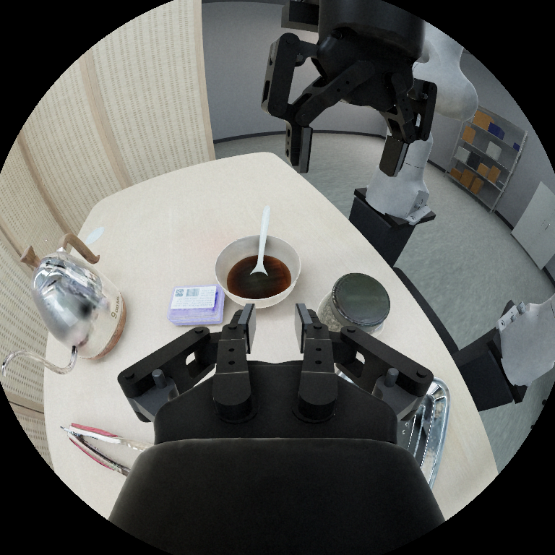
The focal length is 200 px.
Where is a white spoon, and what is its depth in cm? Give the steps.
Pixel: (267, 212)
Opposite edges: (259, 271), (264, 206)
Size in the image = √((264 - 259)² + (271 - 206)²) = 65 px
Physical size ≈ 10.4 cm
Distance from the camera = focal length · physical size / size in the image = 200 · 10.4 / 65 = 32.0 cm
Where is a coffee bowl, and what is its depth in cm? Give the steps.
Pixel: (269, 292)
Opposite edges: (214, 271), (300, 271)
Size in the image = 300 - 214 = 86 px
Physical size ≈ 11.7 cm
Distance from the camera = focal length · physical size / size in the image = 200 · 11.7 / 86 = 27.2 cm
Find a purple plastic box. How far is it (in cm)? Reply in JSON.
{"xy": [191, 298], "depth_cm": 27.0}
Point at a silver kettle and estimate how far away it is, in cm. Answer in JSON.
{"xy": [66, 298], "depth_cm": 15.8}
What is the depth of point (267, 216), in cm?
30.9
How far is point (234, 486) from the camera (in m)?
0.015
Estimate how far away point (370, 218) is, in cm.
47.8
